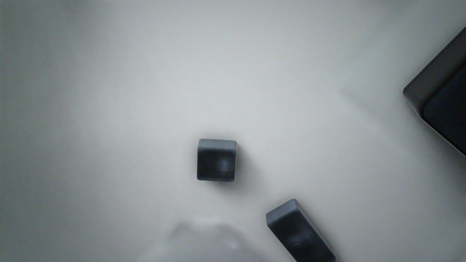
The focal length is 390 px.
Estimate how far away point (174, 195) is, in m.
0.174
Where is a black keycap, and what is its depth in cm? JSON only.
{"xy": [221, 163], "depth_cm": 15.7}
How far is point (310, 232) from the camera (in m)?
0.170
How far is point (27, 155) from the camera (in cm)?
16.7
